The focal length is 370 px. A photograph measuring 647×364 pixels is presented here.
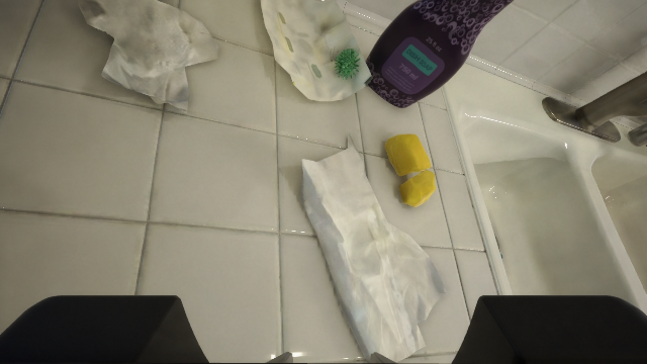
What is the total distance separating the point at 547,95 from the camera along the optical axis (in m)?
0.76

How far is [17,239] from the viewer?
0.25 meters

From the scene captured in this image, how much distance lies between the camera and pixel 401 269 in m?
0.39

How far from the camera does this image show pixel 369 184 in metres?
0.42

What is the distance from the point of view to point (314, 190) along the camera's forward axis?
355 mm

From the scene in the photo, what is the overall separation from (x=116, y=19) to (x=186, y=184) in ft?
0.55

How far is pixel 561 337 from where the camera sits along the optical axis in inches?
1.62

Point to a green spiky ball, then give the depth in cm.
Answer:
(348, 62), 45.5 cm

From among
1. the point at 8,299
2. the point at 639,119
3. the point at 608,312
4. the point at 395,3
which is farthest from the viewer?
the point at 639,119

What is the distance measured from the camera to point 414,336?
35.8 cm

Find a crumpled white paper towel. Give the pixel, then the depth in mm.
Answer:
(371, 277), 356 mm

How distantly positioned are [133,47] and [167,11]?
61 millimetres

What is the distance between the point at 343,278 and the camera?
338 mm

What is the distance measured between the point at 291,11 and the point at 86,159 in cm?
31.9

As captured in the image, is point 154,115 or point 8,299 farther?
point 154,115

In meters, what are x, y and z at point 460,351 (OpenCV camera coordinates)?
(0.021, 0.025, 0.055)

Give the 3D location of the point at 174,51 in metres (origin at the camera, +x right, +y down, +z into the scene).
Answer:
(-0.150, -0.132, 0.369)

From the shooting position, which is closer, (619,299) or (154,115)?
(619,299)

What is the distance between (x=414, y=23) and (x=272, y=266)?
0.31m
